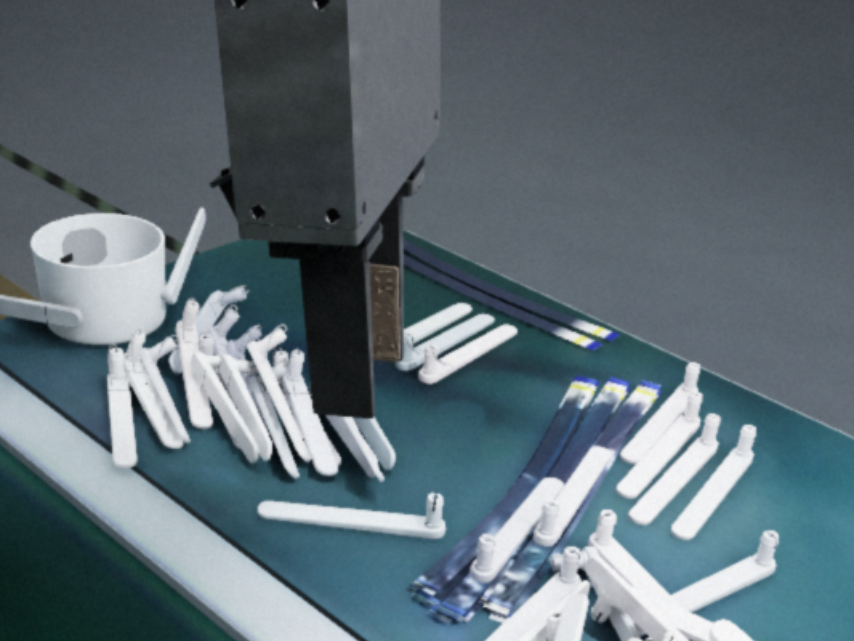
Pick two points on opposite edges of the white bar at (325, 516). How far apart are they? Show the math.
Real size ≈ 10.1 cm
Opposite edges: (259, 516), (442, 516)
Size in the image = 442 - 259 = 183 px
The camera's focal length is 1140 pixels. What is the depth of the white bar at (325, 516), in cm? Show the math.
Depth = focal length * real size / size in the image = 1140 * 10.1 / 183 = 62.9 cm
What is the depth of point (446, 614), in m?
0.573
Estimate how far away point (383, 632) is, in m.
0.566
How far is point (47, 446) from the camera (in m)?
0.678
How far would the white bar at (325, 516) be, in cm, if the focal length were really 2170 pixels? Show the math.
Depth = focal length * real size / size in the image = 2170 * 10.1 / 183 = 119.8 cm
